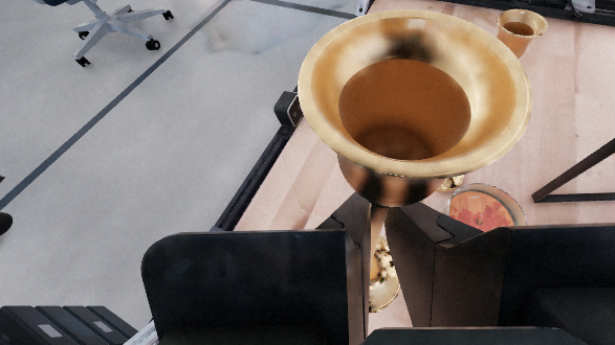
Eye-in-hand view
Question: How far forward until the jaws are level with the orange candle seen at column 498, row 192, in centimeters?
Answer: 16.8 centimeters

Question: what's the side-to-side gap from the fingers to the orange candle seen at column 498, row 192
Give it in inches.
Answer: 6.0 inches right

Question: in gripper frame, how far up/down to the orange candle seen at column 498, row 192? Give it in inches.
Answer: 2.9 inches down

